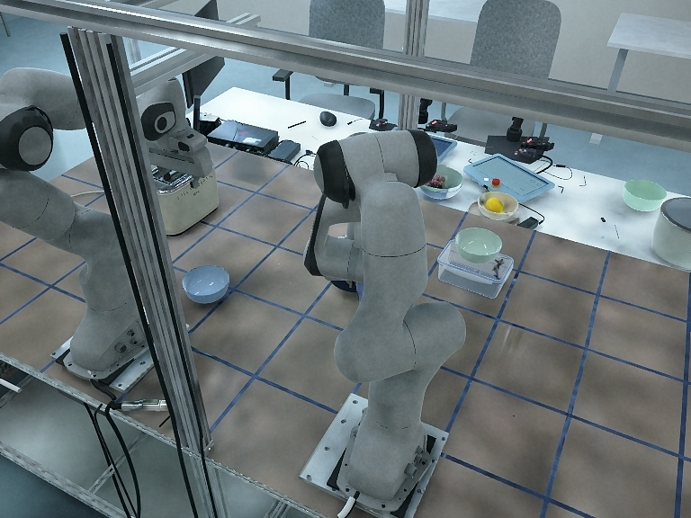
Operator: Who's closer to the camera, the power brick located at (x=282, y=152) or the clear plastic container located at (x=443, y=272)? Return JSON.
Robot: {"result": "clear plastic container"}
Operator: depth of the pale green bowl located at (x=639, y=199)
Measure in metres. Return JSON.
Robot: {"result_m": 2.16}
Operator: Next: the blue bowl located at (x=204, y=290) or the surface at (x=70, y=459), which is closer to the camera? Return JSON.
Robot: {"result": "blue bowl located at (x=204, y=290)"}
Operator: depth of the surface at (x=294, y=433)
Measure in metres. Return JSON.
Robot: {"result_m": 1.34}
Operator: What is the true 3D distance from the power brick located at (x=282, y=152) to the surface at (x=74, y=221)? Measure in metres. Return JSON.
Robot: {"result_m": 1.30}
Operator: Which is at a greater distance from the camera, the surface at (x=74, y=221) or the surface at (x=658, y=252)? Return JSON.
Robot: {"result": "surface at (x=658, y=252)"}
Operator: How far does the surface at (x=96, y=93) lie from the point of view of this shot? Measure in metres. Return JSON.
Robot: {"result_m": 0.79}
